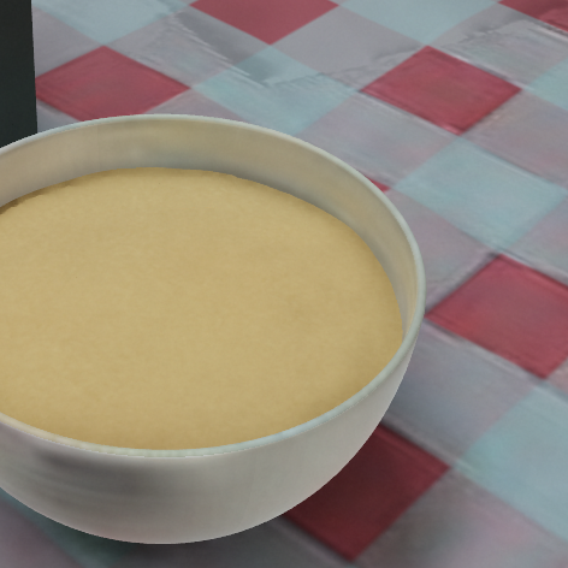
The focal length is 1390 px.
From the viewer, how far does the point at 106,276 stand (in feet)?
1.033

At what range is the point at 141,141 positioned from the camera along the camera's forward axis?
34.8 centimetres

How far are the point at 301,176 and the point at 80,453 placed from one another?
0.365 feet

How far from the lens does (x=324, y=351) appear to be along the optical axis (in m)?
0.300

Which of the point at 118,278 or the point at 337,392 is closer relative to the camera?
the point at 337,392

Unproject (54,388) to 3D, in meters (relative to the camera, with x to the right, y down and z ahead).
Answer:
(-0.047, 0.022, 0.288)

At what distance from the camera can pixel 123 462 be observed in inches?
10.20

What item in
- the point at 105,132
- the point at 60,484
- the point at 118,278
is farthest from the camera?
the point at 105,132

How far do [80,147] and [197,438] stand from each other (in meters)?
0.097

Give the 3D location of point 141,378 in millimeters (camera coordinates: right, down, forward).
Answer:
(-30, 20, 291)

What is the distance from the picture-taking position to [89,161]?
346 millimetres

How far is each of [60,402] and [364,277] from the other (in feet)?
0.262

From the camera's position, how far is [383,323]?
0.311m

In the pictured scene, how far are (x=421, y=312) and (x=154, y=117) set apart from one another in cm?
9.3

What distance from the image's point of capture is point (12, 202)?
336mm

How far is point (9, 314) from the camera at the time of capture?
30.4cm

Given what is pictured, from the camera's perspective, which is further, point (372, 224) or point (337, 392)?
point (372, 224)
